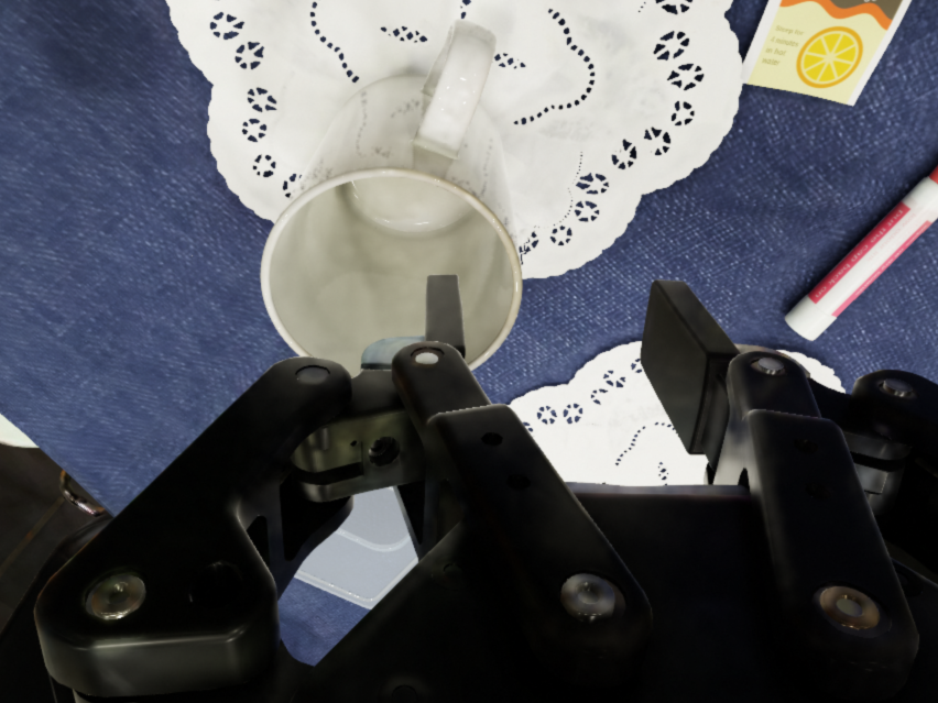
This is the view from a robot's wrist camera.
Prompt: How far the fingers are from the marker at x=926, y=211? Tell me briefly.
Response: Distance from the fingertips to the marker at x=926, y=211: 26.8 centimeters.

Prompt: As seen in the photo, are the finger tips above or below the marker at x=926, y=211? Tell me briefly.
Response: In the photo, the finger tips are below the marker at x=926, y=211.

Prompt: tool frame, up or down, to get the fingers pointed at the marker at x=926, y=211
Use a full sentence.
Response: To aim directly at the marker at x=926, y=211, the end effector must shift, in its own frame, down.

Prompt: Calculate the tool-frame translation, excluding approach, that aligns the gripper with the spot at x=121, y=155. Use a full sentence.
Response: In the gripper's own frame, pointing the fingers straight at the spot at x=121, y=155 calls for a shift of 18.1 centimeters to the left and 1.4 centimeters down.

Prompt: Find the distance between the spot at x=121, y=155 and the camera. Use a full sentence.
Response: The camera depth at the spot at x=121, y=155 is 36.8 centimeters.

